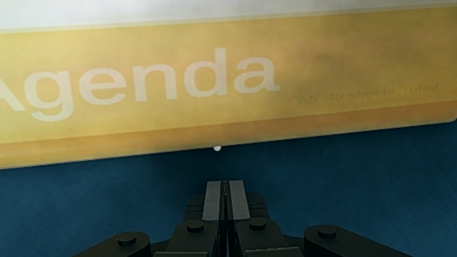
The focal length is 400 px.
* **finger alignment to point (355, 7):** Right: 0.05 m and up: 0.08 m.
